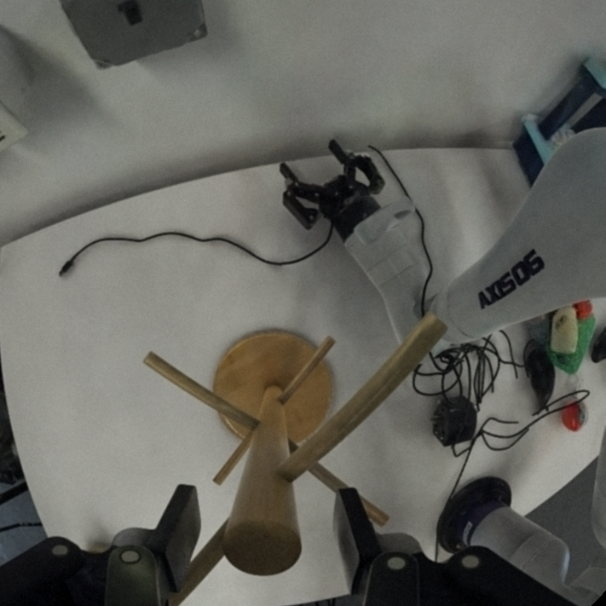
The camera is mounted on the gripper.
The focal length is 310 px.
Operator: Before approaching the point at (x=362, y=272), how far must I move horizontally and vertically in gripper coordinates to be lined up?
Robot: 12.7cm to the right, 12.1cm up
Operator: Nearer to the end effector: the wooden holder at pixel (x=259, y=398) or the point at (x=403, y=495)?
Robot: the wooden holder at pixel (x=259, y=398)
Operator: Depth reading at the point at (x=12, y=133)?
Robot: around 18.0cm
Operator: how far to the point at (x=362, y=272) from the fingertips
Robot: around 38.1cm
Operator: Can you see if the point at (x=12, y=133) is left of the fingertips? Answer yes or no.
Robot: yes
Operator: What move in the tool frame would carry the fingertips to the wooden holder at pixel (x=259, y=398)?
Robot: 2.2cm to the left, 5.2cm down, 29.7cm forward
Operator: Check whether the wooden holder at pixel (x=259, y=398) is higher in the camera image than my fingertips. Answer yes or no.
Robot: yes
